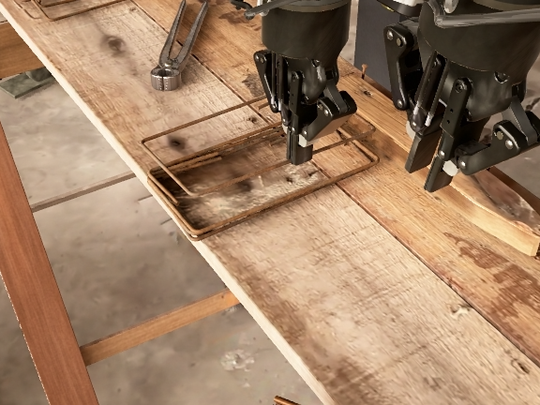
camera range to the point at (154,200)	1.943 m
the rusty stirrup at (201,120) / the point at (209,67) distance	0.179 m
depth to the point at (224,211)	0.753 m
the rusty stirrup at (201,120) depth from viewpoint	0.796 m
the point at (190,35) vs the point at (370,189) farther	The point at (190,35)
